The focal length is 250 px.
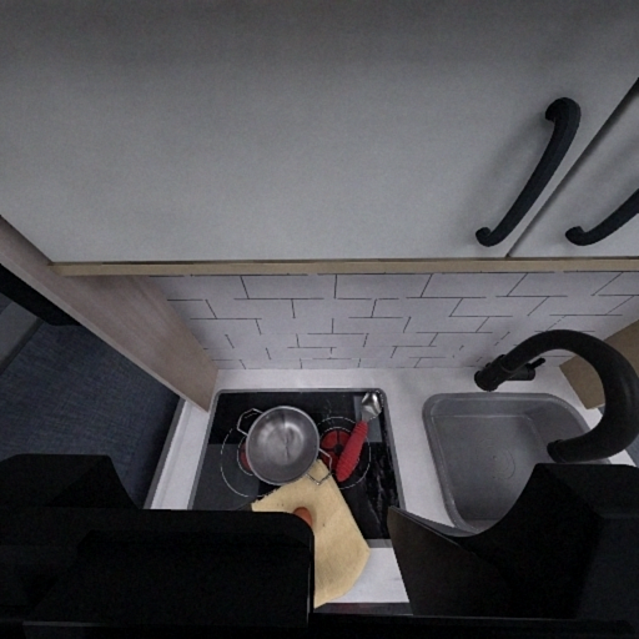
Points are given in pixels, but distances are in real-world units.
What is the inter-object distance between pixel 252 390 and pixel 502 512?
0.418 m

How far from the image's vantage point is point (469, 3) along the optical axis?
3.06 inches

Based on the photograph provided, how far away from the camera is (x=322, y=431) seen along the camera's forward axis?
0.369m

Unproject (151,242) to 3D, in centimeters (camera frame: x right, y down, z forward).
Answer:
(-10.1, -4.6, 14.8)

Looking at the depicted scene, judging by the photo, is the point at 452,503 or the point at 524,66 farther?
the point at 452,503

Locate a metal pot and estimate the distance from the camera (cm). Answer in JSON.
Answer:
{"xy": [282, 449], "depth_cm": 35.4}

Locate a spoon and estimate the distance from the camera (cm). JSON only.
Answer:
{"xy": [371, 403], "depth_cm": 39.0}

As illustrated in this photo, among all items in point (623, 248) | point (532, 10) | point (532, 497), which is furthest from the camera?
point (623, 248)

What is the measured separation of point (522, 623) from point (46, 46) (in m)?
0.183

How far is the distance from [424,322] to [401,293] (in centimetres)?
7.3

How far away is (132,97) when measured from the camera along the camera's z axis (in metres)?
0.095

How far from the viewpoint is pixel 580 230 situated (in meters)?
0.140

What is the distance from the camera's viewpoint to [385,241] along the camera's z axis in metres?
0.149

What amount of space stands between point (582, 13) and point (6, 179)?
0.240 meters

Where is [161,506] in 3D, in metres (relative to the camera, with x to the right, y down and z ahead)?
(-0.205, 0.242, 0.320)

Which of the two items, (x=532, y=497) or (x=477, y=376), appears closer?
(x=532, y=497)

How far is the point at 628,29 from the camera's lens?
0.082 m

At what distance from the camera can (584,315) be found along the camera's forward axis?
1.034 ft

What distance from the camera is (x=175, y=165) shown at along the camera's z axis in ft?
0.375
